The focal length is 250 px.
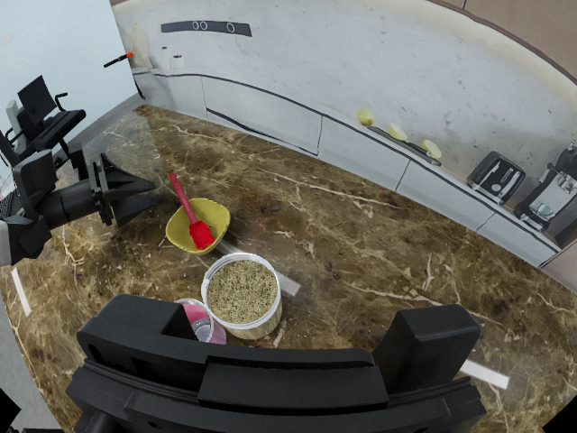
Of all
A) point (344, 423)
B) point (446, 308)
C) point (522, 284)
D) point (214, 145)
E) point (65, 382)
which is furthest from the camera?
point (214, 145)

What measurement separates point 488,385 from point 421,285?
209 millimetres

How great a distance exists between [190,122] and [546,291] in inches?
37.46

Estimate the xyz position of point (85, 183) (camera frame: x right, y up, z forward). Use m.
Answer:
(-0.313, 0.051, 0.292)

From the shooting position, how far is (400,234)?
39.3cm

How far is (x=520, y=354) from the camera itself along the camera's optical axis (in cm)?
24.4

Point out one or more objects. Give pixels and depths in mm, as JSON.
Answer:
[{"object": "round jar", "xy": [254, 309], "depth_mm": 254}, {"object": "red spoon", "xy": [202, 239], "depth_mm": 372}]

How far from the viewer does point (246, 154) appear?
0.512 m

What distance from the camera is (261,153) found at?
0.513 meters

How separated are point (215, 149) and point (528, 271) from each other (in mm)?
735

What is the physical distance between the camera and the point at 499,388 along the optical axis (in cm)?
21.9

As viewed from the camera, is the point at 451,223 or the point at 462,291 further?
the point at 451,223

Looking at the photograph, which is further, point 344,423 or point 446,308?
point 446,308

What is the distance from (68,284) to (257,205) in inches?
15.54

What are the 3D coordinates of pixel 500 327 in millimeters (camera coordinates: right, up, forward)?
(355, -185, 280)

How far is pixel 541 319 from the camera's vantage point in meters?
0.271

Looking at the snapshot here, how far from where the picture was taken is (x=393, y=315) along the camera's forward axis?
31.2 centimetres

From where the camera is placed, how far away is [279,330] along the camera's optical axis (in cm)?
30.3
